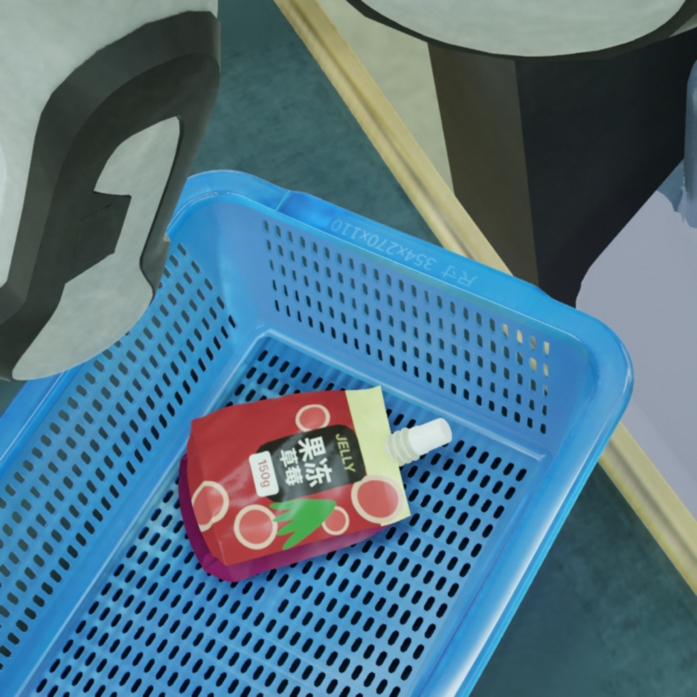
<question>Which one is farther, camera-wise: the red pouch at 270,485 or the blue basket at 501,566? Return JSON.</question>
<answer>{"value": "red pouch"}</answer>
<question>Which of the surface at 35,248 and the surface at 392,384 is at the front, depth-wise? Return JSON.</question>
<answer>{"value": "surface at 35,248"}</answer>
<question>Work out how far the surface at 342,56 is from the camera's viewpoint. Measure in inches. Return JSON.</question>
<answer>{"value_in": 40.0}</answer>
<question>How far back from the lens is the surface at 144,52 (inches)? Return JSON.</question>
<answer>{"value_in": 17.6}</answer>
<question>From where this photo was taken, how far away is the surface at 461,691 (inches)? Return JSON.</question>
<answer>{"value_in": 27.4}</answer>
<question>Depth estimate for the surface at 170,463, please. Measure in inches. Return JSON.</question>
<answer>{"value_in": 34.8}</answer>
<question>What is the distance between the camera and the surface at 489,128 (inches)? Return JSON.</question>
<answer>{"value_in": 44.6}</answer>
